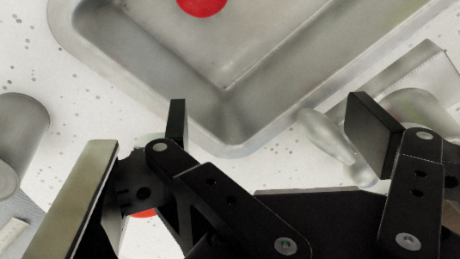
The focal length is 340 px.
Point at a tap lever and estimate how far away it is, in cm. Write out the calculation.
Location: (325, 140)
Edge pixels: (300, 110), (373, 185)
Apparent size = √((373 - 300)² + (185 - 110)²) = 105 px
True size ≈ 7.4 cm
Depth = focal length × true size / apparent size = 340 × 7.4 / 105 = 24.0 cm
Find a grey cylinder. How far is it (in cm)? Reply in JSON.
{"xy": [8, 148], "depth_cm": 20.2}
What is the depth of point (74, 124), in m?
0.26
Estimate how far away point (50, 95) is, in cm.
24.4
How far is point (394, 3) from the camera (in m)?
0.24
